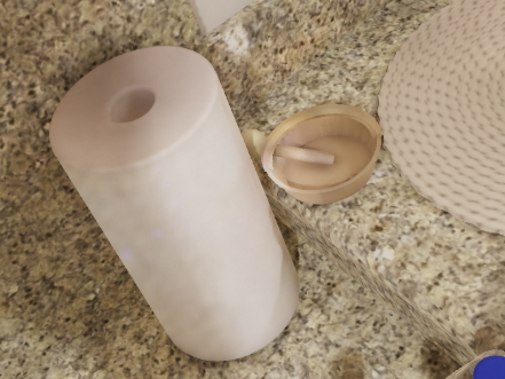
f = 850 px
width of the paper towel roll:
14.2 centimeters
the paper towel roll max extent:
31.5 centimeters
deeper object, the paper towel roll vs the small oval basket located at [328, 133]:
the small oval basket
